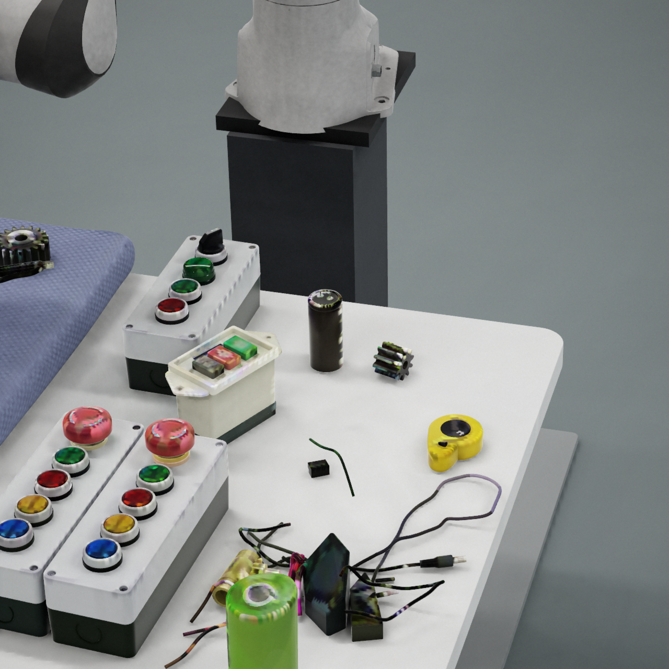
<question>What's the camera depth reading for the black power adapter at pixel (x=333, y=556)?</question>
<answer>1.70m</answer>
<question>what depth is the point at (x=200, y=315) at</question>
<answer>1.95m</answer>
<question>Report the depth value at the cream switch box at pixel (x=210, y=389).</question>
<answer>1.84m</answer>
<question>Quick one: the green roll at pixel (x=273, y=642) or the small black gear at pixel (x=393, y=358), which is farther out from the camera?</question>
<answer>The small black gear</answer>
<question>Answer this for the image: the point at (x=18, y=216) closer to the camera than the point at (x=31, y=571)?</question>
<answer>Nope</answer>
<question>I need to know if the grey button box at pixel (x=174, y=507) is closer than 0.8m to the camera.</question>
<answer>Nope</answer>
